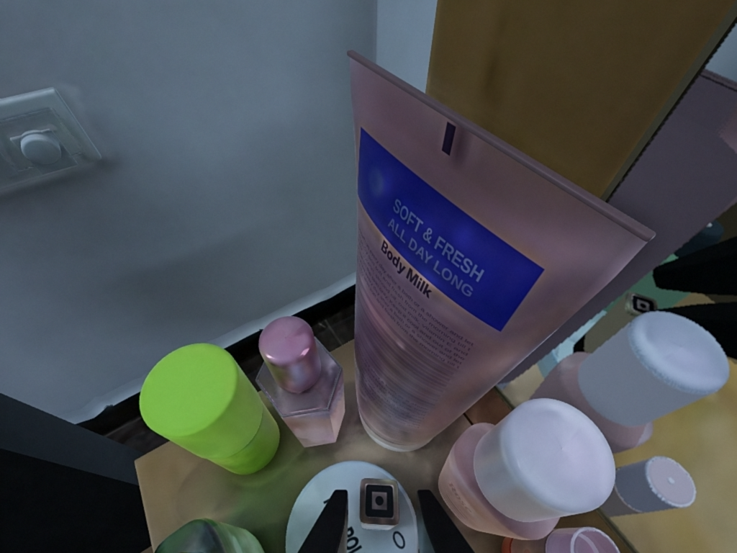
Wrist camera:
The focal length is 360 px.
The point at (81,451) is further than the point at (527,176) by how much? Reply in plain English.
With the point at (527,176) set to zero depth, the point at (81,451) sits at 42.6 centimeters.
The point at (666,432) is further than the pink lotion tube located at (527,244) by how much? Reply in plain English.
With the pink lotion tube located at (527,244) set to zero depth, the point at (666,432) sits at 2.7 centimeters.
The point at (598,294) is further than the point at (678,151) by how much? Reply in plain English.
With the point at (678,151) set to zero depth, the point at (598,294) sits at 2.9 centimeters.
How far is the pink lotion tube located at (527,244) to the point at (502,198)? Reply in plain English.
Between the pink lotion tube located at (527,244) and the point at (502,198), the distance is 1.0 centimeters.
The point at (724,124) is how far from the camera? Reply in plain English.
The image puts the point at (724,124) at a depth of 6.1 centimeters.
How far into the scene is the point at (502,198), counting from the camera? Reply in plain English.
From the look of it, the point at (502,198) is 6.9 centimeters from the camera.
